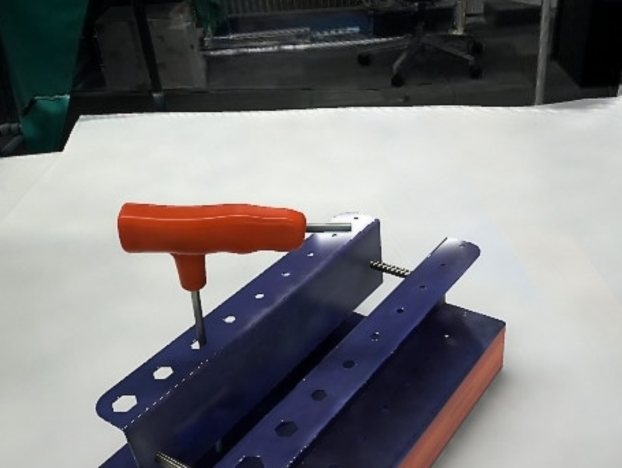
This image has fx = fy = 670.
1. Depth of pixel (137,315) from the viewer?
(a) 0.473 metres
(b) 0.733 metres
a
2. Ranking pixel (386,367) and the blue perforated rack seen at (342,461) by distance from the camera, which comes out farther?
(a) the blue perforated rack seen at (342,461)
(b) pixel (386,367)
b
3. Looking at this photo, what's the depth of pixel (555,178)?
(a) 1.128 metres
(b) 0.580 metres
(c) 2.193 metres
b
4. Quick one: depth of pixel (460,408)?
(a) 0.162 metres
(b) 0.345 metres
b
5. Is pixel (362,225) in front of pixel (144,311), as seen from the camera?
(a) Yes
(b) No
a
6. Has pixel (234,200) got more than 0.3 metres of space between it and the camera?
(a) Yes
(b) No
a
